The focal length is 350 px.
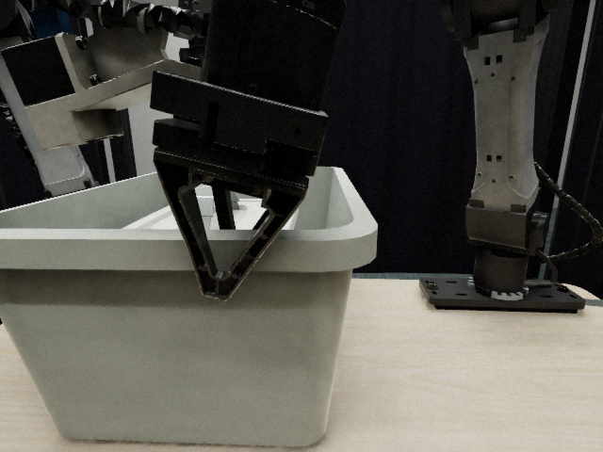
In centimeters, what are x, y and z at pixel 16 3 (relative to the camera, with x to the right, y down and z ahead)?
(-33.4, -26.1, 40.6)

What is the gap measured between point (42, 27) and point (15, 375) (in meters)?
0.35

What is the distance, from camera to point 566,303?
1.470ft

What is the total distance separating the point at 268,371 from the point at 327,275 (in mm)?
84

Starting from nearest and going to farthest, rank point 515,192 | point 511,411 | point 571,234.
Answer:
point 511,411 < point 515,192 < point 571,234

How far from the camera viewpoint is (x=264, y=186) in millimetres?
137

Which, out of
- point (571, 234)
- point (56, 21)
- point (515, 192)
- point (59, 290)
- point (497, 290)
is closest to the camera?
point (56, 21)

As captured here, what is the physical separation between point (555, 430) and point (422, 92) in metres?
1.82

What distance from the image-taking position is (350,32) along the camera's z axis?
1728 millimetres

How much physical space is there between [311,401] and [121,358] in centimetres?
13.5

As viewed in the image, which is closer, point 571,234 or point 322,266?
point 322,266

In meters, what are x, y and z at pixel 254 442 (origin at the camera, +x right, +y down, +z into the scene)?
(-0.035, 0.163, 0.261)

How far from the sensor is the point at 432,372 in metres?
0.35

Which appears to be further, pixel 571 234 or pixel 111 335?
pixel 571 234

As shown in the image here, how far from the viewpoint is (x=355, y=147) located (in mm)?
1890

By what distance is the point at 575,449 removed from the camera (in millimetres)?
262

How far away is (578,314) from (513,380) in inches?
7.96

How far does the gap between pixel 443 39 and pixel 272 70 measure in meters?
1.96

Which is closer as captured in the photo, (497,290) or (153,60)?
(153,60)

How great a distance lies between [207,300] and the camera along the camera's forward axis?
0.705 feet

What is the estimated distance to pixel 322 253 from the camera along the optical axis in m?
0.19

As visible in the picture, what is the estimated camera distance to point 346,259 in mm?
191

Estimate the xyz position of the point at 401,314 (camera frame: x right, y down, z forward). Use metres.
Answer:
(0.133, 0.117, 0.458)
